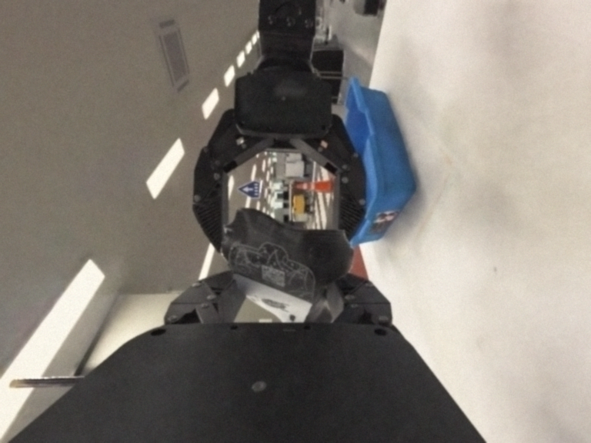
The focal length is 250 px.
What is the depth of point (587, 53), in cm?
17.7
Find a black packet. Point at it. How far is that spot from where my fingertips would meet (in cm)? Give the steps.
Where the fingertips would meet: at (286, 279), depth ≈ 20.4 cm
Black packet: at (252, 247), depth ≈ 14.2 cm
Forward = object depth − fingertip depth = 14.2 − 20.4 = -6.2 cm
Right of the fingertips ≈ -1.7 cm
Down from the fingertips ≈ -3.3 cm
Total distance = √(forward² + right² + down²) = √((-6.2)² + (-1.7)² + (-3.3)²) = 7.2 cm
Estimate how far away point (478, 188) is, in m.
0.278
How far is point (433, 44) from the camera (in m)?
0.364
